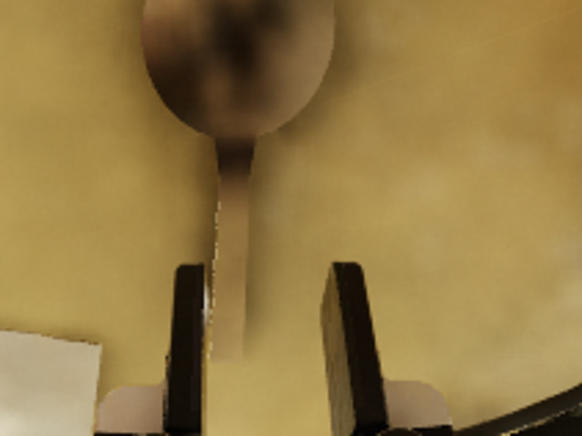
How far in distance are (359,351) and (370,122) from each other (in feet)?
0.159

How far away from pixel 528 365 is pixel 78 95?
197 millimetres

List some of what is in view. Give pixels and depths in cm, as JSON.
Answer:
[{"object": "utensil", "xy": [208, 12], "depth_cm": 9.5}]

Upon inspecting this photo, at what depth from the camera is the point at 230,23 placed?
0.323 ft

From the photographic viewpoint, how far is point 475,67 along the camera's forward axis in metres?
0.115

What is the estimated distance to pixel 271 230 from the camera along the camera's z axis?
0.140m

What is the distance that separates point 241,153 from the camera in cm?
11.1

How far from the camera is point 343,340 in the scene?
0.106 meters

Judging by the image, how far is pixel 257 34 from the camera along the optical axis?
100mm

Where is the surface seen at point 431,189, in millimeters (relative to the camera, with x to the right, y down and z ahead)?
(35, -7, 138)

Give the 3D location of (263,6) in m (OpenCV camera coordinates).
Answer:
(-0.004, -0.037, 0.096)

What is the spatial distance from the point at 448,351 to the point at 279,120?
0.124 meters

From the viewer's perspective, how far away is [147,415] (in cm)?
9.5

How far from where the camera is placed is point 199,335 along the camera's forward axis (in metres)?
0.104
